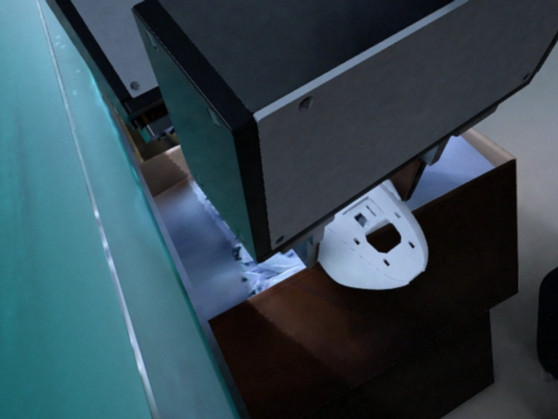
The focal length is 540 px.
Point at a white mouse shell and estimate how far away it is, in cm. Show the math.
Location: (358, 268)
Endpoints: (330, 276), (415, 219)
Size in pixels = √((415 - 330)² + (276 - 219)²) = 102 px
Physical size ≈ 5.5 cm
Depth = focal length · physical size / size in pixels = 540 · 5.5 / 102 = 29.1 cm
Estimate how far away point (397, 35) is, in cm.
12.8
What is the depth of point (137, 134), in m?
1.180
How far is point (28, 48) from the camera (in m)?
1.063
